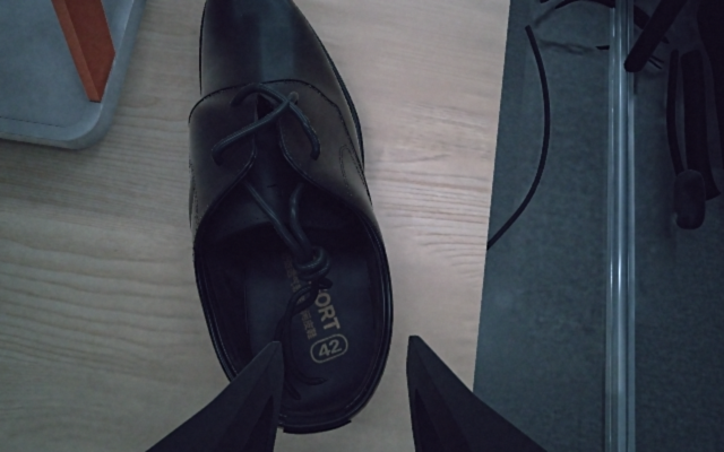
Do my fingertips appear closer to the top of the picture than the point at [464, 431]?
yep

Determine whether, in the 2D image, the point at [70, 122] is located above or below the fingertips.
above

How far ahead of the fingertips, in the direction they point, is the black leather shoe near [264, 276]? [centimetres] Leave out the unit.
8.5

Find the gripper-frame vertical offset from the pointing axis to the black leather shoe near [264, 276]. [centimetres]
2.6 down

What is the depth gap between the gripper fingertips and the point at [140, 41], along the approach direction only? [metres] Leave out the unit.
0.207

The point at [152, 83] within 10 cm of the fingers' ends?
nope

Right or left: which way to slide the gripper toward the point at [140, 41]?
left

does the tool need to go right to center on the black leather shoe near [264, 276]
nope

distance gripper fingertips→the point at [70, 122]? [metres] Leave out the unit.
0.242

